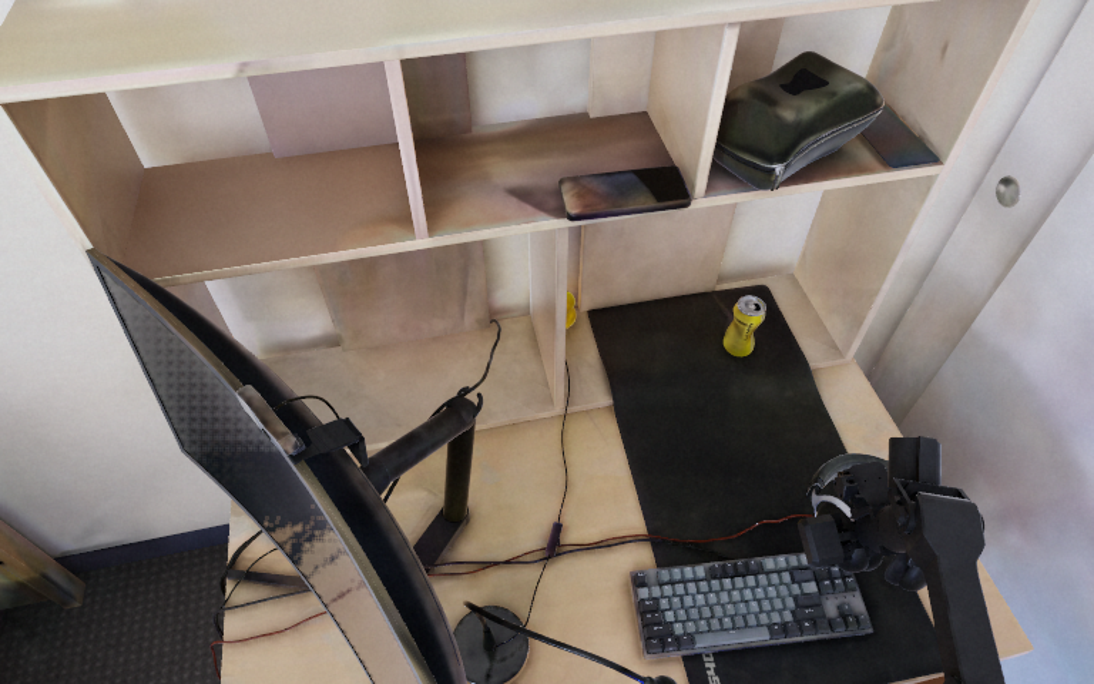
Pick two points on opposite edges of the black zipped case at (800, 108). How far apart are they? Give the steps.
Physical span ≈ 22.1 cm
Edges: (719, 162), (855, 73)
Span in pixels = sqrt((855 - 719)^2 + (162 - 73)^2) = 163 px
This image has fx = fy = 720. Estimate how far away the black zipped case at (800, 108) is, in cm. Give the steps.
Distance from the camera = focal length * physical span / span in pixels = 720 * 22.1 / 163 = 97.6 cm
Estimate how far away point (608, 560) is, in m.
1.199
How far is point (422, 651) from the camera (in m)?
0.589
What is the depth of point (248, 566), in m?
1.192
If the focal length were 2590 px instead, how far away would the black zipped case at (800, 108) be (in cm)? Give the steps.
Distance from the camera = focal length * physical span / span in pixels = 2590 * 22.1 / 163 = 351.2 cm
